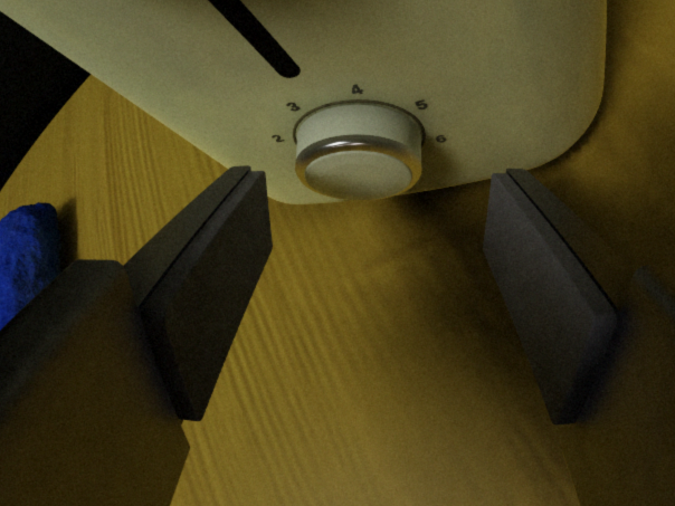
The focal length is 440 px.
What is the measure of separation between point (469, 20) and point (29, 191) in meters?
0.34

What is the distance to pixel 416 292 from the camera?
0.13m

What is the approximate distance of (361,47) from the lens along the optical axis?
69mm

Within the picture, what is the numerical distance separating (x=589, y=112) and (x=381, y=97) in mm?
59

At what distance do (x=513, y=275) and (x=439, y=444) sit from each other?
2.66 inches

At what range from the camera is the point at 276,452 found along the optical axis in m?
0.14

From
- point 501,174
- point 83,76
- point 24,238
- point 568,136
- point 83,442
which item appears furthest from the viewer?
point 83,76

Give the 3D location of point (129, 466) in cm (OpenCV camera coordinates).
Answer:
(-2.2, 2.2, 3.8)

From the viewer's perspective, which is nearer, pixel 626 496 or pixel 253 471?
pixel 626 496

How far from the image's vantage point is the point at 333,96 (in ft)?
0.27

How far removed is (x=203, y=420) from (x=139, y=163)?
13.7cm

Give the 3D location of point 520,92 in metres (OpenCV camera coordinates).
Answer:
(0.036, -0.033, 0.080)

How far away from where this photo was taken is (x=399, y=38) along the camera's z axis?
67 mm

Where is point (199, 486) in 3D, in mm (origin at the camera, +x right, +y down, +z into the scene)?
(-53, 87, 145)

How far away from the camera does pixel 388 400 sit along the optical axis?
0.12 meters

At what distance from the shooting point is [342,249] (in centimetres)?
14.4

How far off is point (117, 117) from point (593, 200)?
0.26 meters

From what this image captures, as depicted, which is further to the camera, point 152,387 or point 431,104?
point 431,104

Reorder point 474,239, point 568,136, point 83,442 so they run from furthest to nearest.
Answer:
point 474,239, point 568,136, point 83,442

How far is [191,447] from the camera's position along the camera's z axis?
0.495ft

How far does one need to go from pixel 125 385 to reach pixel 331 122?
0.06 metres

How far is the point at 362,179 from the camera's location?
0.305 feet
